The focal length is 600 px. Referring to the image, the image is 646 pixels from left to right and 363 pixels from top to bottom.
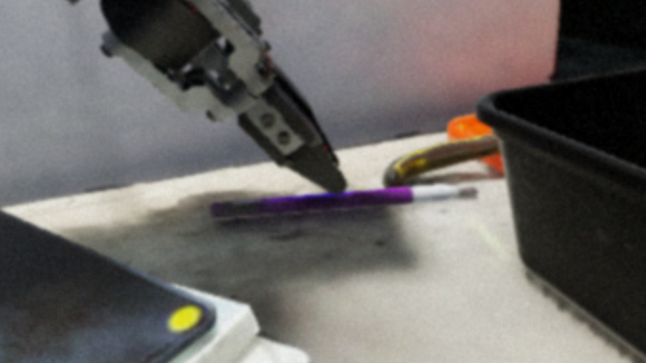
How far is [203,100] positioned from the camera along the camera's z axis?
214mm

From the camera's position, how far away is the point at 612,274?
0.176 m

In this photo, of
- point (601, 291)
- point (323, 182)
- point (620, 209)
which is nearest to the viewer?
point (620, 209)

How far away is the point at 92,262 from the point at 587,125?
184 mm

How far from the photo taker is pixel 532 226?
8.15 inches

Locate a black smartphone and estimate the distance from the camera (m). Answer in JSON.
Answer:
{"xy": [20, 346], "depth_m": 0.153}

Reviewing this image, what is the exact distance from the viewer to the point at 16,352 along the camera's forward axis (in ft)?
0.495

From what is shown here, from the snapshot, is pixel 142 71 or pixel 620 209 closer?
pixel 620 209

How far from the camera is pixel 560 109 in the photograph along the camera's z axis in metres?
0.227

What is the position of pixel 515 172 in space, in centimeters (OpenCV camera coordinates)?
(6.4, -0.3, 20.5)

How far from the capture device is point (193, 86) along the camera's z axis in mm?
209

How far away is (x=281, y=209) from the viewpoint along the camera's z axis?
274 millimetres

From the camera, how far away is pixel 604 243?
174 mm

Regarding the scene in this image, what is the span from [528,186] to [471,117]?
0.553 feet

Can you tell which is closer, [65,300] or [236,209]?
[65,300]

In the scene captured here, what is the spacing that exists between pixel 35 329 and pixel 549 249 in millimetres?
157

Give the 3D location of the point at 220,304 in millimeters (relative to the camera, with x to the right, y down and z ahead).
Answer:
(-30, 35, 176)

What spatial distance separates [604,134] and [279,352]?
5.95 inches
